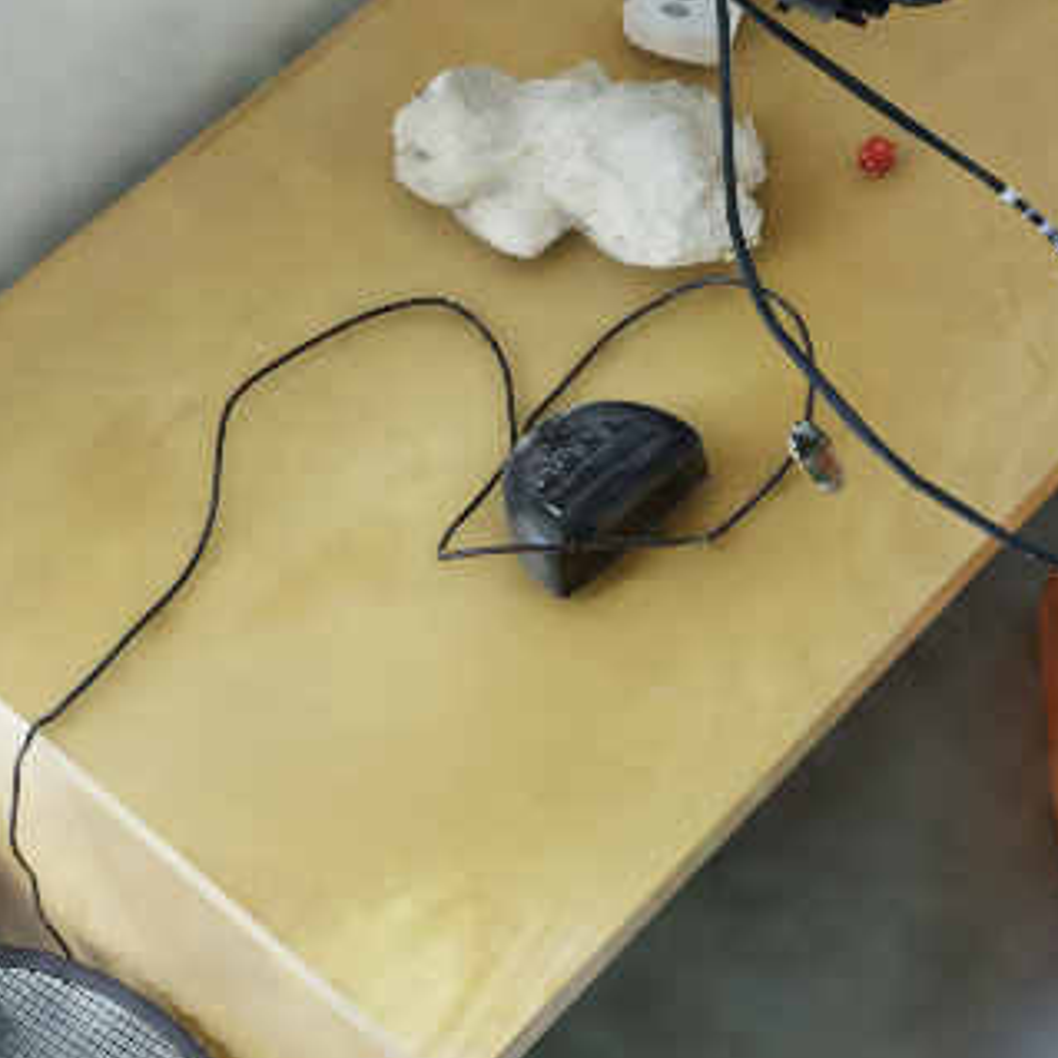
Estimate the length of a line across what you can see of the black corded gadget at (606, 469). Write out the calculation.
Actual size ~ 9.9 cm
Opposite edges: (500, 476), (709, 463)
Size in the image = sqrt((709 - 500)**2 + (476 - 463)**2) = 209 px
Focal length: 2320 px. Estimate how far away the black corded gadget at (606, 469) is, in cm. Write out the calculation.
Depth = focal length * actual size / size in the image = 2320 * 9.9 / 209 = 109.9 cm
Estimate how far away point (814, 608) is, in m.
1.063
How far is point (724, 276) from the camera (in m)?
1.142
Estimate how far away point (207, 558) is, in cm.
111.7
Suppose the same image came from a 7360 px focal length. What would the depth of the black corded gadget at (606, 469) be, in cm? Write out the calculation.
Depth = focal length * actual size / size in the image = 7360 * 9.9 / 209 = 348.6 cm
